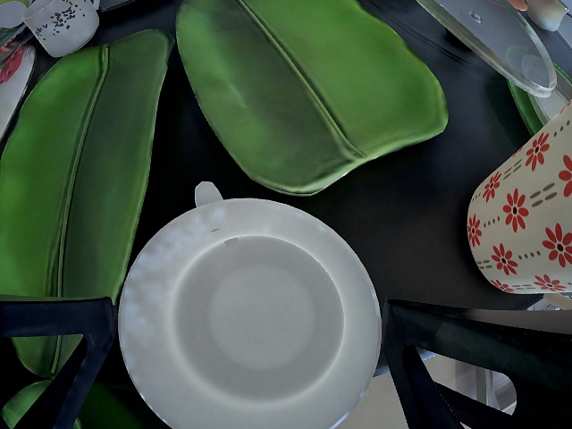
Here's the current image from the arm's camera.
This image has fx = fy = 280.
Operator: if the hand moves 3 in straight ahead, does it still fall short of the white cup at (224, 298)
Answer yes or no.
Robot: No.
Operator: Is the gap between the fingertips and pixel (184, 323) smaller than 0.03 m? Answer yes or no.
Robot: No.
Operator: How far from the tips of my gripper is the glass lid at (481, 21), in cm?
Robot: Approx. 29.0 cm.
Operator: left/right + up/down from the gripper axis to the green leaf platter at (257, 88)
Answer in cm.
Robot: Left by 0.3 cm, up by 9.9 cm.
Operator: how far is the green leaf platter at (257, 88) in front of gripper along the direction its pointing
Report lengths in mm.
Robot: Approx. 92 mm.
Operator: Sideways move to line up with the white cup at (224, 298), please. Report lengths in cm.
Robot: Left by 1.3 cm.
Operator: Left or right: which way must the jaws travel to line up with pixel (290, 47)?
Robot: Right.
